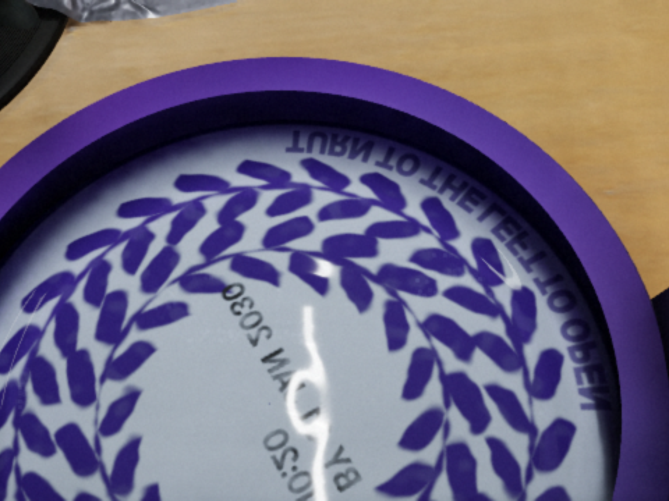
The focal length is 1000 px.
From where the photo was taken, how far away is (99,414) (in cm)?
9.0

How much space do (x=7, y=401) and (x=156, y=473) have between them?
0.053ft

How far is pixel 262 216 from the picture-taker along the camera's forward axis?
0.324 ft

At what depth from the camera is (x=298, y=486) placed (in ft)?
0.28

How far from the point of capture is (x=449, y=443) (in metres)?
0.09

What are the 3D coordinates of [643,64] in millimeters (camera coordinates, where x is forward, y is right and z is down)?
(201, 61, -37)

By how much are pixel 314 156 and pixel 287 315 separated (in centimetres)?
1.9

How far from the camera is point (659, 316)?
0.08 metres

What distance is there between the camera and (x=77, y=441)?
0.09 meters

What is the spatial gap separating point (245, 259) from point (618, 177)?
11.0 cm

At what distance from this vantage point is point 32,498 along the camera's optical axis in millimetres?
87

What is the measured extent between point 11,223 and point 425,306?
42 millimetres

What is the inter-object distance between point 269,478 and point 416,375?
16mm

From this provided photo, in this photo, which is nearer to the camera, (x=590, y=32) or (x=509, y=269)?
(x=509, y=269)

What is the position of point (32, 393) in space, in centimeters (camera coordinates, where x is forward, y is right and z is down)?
(9.2, -2.8, 1.3)

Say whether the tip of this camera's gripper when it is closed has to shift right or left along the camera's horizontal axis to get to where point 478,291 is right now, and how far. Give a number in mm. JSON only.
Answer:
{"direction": "right", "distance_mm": 21}

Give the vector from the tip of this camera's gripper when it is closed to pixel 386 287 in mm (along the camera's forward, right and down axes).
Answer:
(3, 12, -6)

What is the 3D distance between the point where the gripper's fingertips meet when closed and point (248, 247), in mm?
12

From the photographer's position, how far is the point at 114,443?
0.291 ft

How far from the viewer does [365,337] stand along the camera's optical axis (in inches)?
3.62

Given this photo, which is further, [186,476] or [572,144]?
[572,144]

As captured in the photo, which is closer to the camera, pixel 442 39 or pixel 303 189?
pixel 303 189

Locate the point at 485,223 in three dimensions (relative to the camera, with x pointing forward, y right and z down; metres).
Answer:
(0.099, 0.015, -0.003)
